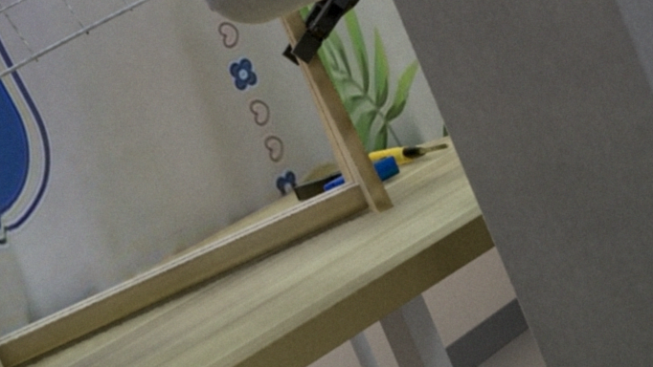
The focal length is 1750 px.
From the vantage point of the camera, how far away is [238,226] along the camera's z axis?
1810mm

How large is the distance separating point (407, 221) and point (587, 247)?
0.956 ft

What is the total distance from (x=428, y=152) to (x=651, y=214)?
0.718 meters

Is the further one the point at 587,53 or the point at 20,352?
the point at 20,352

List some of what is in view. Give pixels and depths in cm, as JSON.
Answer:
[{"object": "light wooden stand", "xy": [47, 329], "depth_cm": 145.3}]

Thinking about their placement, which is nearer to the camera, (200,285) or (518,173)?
(518,173)

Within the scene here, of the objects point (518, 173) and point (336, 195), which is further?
point (336, 195)

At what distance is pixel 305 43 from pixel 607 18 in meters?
0.505

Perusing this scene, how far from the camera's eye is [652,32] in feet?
3.372

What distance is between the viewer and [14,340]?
144.8 centimetres

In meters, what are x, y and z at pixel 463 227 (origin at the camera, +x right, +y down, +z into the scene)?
(0.096, 0.031, 1.224)

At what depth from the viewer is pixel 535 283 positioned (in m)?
1.114

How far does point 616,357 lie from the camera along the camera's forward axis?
1.095 meters

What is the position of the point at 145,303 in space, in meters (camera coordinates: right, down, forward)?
(-0.153, 0.101, 1.468)

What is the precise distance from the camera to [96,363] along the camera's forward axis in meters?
1.305

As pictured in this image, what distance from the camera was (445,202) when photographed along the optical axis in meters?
1.368

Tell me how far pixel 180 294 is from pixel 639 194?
0.547 metres

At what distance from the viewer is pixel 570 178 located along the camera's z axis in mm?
1069
